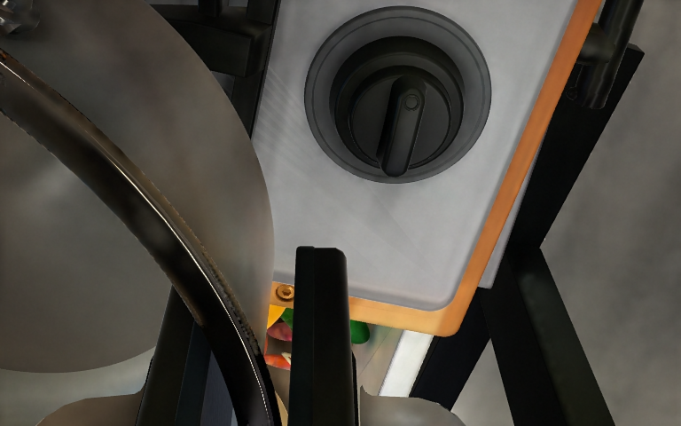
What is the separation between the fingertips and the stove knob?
Approximately 0.082 metres
